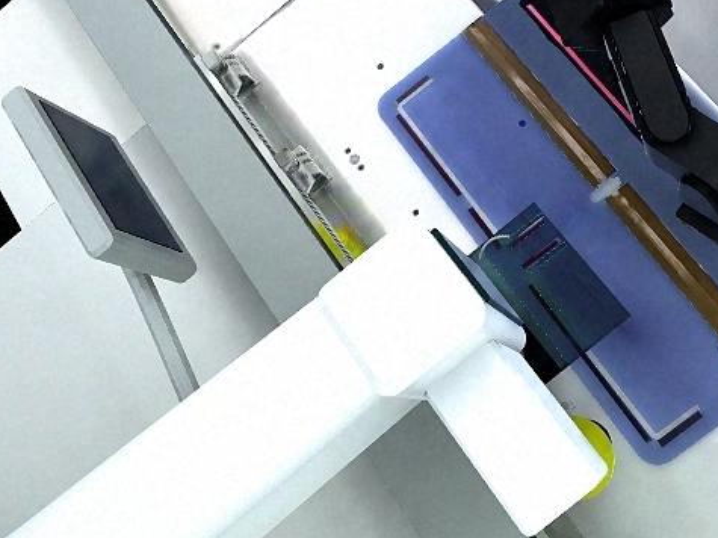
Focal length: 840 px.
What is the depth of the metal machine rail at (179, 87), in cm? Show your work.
Real size ≈ 16.0 cm
Endpoints: (140, 114), (231, 53)
Size in pixels = √((231 - 140)² + (114 - 53)²) = 110 px
Distance from the camera = focal length · real size / size in pixels = 840 · 16.0 / 110 = 122.2 cm
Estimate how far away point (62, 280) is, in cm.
128.3
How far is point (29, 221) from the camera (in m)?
1.327
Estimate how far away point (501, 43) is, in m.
1.183
